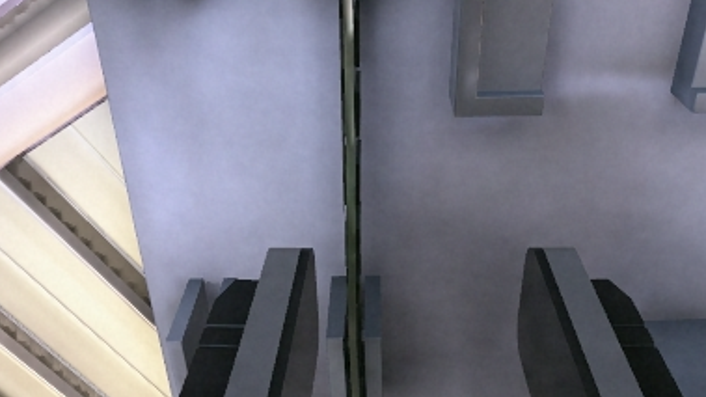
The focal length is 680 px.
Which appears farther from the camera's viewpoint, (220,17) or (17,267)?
(17,267)

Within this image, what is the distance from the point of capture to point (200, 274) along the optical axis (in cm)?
17.2

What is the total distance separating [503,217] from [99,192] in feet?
0.321

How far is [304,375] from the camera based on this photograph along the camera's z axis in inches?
3.93

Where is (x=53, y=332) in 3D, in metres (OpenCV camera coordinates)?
(-0.082, 0.037, 0.190)

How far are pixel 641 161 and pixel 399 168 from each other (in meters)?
0.056

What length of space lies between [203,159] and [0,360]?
94 millimetres

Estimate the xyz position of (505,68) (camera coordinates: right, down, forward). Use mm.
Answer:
(30, -26, 134)

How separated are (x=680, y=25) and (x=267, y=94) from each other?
88 mm

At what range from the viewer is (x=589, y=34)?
0.455ft

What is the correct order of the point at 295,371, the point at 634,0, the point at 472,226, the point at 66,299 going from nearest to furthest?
the point at 295,371
the point at 634,0
the point at 472,226
the point at 66,299

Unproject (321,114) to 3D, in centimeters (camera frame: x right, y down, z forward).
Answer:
(-0.7, -1.8, 14.9)

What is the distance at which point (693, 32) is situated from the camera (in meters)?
0.134

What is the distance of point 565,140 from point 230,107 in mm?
75

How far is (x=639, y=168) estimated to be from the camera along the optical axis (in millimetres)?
154

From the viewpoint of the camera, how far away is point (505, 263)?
0.554 feet

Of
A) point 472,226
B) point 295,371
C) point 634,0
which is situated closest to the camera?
point 295,371

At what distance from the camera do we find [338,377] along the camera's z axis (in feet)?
0.517

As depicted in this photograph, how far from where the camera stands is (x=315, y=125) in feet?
0.494

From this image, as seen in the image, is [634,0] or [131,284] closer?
[634,0]

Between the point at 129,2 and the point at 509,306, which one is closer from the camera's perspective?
the point at 129,2

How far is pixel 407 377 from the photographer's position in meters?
0.189
